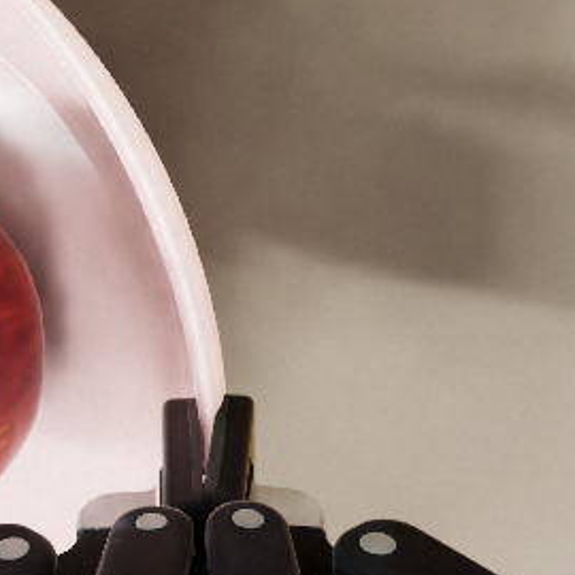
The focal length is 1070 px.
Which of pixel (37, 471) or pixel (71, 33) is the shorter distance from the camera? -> Pixel (71, 33).
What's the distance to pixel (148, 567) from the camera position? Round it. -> 6 inches.
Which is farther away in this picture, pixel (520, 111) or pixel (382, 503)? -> Pixel (382, 503).
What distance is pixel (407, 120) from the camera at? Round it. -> 9 inches.
